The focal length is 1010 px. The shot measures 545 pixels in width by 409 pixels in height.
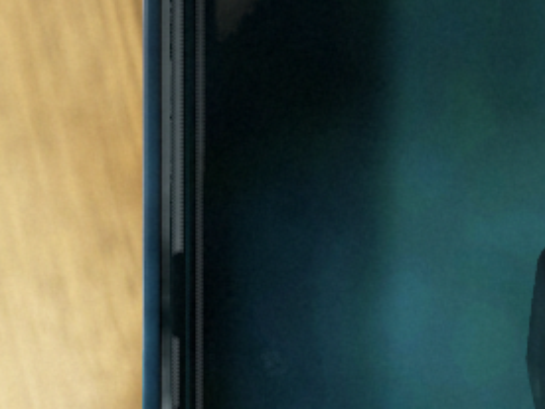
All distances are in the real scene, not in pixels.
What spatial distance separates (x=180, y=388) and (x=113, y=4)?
6.3 cm

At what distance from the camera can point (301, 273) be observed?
12.8cm

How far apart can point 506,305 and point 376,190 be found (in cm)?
2.4

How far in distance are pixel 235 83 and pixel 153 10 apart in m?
0.039

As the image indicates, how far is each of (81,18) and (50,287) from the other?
35 millimetres

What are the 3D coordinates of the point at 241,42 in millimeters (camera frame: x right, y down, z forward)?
(-4, -20, 128)

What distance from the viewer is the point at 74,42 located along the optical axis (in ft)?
0.435

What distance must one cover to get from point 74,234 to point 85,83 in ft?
0.065

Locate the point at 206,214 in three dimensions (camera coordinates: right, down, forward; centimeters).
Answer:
(-0.8, 0.1, 12.6)

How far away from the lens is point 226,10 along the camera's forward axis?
12.8 cm

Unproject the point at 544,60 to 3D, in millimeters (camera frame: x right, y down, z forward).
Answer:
(37, -19, 137)

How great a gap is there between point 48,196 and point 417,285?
5.0 centimetres

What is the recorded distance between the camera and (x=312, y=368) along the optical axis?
0.419 feet

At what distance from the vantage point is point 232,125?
0.127m

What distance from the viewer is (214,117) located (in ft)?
0.415

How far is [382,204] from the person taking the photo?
0.131 metres

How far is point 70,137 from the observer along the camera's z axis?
0.132 meters

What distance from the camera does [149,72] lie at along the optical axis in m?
0.088
